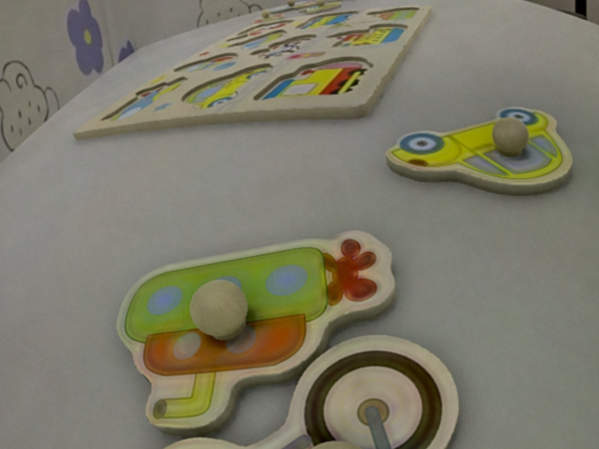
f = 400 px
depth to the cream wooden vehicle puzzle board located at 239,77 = 267 mm.
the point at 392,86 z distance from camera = 203 mm.
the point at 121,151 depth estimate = 217 mm.
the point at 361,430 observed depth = 64 mm.
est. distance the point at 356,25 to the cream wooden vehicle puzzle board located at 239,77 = 135 mm.
